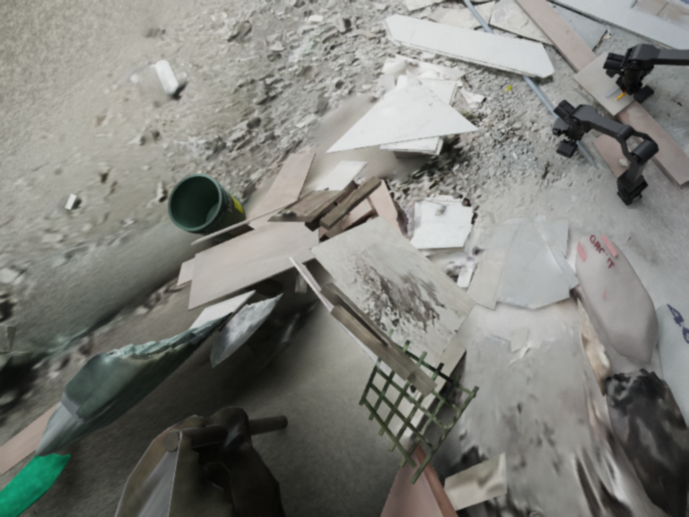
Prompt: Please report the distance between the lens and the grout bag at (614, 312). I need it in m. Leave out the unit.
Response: 1.85

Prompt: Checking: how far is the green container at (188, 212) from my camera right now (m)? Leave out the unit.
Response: 2.46

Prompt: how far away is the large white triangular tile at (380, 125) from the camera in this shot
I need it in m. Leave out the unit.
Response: 2.25

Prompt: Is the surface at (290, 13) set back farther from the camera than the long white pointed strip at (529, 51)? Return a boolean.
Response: True

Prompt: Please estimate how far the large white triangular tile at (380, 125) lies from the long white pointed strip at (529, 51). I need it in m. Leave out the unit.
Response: 0.70

